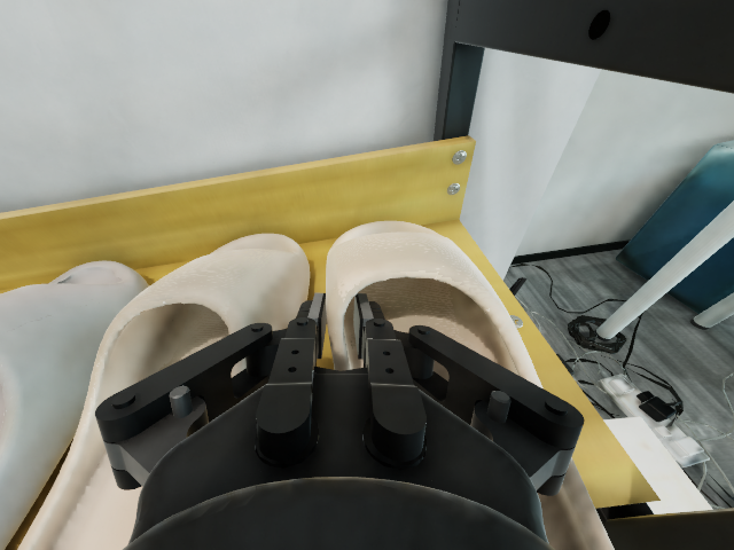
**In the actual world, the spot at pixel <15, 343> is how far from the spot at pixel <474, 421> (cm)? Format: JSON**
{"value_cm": 24.5}

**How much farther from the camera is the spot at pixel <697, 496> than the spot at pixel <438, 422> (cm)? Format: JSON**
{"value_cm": 62.1}

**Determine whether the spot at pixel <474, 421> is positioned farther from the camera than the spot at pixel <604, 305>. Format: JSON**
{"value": false}

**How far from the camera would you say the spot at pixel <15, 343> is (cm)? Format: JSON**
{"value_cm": 13.4}

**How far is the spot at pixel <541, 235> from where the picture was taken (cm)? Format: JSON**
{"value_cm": 132.2}

